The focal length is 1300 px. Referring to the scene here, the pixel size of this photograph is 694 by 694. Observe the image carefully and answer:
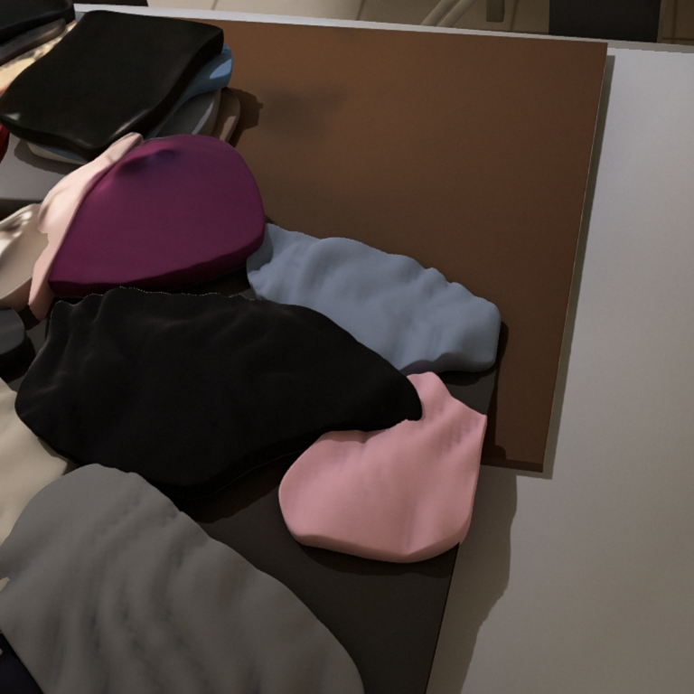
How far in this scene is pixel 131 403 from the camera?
3.708 ft

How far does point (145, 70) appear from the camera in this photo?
1.46 metres

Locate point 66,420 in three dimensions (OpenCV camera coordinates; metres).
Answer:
(-0.240, 0.063, 1.112)

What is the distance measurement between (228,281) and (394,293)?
0.550 ft

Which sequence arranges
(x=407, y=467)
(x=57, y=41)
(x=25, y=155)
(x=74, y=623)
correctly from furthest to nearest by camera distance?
1. (x=57, y=41)
2. (x=25, y=155)
3. (x=407, y=467)
4. (x=74, y=623)

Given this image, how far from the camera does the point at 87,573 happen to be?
104.3 centimetres

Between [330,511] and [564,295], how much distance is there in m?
0.39

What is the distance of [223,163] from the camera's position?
1.36m

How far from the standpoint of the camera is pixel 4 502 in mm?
1087

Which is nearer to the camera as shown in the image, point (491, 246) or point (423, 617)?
point (423, 617)

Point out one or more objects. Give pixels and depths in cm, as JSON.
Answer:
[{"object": "purple garment", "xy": [164, 219], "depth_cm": 128.8}, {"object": "pale pink garment", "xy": [55, 222], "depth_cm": 131.8}, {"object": "folded black garment", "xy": [112, 80], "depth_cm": 144.9}]

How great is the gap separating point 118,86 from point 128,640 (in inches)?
26.56

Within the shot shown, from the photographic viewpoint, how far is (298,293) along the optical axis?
1268mm

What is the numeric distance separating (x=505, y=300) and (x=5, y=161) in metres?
0.59

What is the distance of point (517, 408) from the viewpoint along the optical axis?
124.9 centimetres

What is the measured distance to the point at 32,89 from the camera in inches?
57.34

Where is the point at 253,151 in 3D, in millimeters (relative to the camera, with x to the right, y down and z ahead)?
(-109, -228, 1516)
